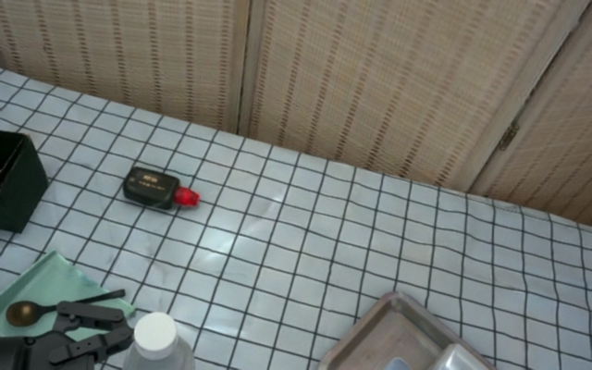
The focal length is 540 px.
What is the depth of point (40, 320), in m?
0.660
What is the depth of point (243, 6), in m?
0.953
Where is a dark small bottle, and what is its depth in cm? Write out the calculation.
Location: (157, 189)
Opposite edges: (124, 179), (173, 195)
Size in pixels = sqrt((173 - 124)^2 + (195 - 179)^2) = 52 px
Physical size ≈ 7.4 cm
Distance = focal length * physical size / size in pixels = 540 * 7.4 / 52 = 76.8 cm
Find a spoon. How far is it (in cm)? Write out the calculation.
Location: (19, 315)
Opposite edges: (31, 301), (31, 324)
Size in pixels = 324 - 301 = 23 px
Physical size ≈ 2.9 cm
Distance = focal length * physical size / size in pixels = 540 * 2.9 / 23 = 68.1 cm
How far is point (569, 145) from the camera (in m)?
0.923
